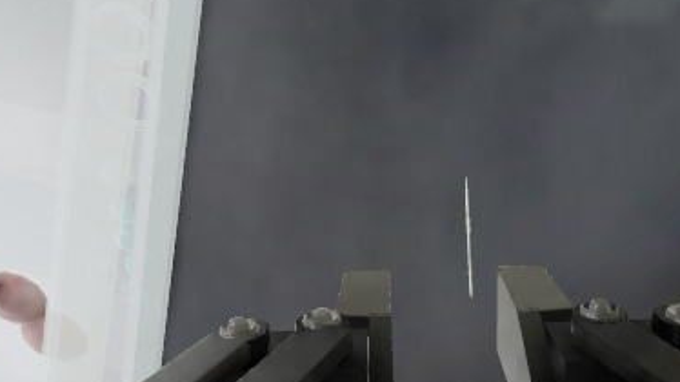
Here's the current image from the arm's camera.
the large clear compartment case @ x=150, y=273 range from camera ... 19.4 cm.
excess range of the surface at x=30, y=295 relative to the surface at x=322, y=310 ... 7.1 cm.
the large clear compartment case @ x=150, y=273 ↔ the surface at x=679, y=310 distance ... 13.6 cm.
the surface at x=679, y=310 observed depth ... 9.1 cm.
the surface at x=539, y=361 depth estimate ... 9.8 cm.
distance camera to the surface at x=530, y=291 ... 11.2 cm.
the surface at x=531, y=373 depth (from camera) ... 9.6 cm.
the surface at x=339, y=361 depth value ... 9.0 cm.
